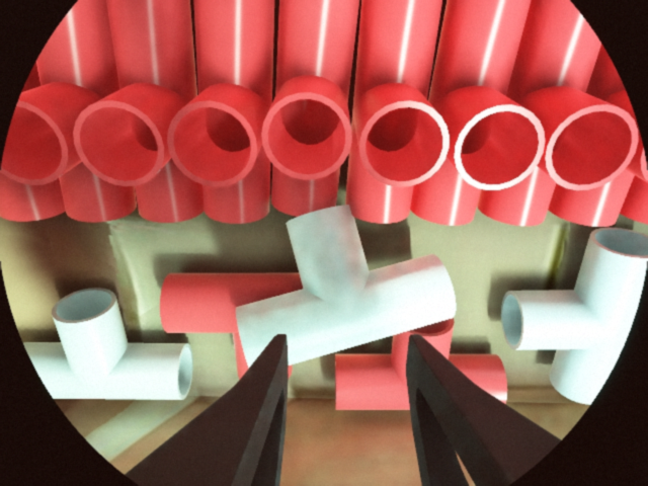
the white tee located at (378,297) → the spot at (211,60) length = 8.9 centimetres
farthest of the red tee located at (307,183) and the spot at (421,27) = the red tee located at (307,183)
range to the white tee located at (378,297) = 15.5 centimetres
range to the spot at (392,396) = 19.8 centimetres
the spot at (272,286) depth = 18.0 centimetres
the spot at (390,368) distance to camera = 20.1 centimetres
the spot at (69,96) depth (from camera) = 13.1 centimetres
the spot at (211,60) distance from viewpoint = 13.6 centimetres
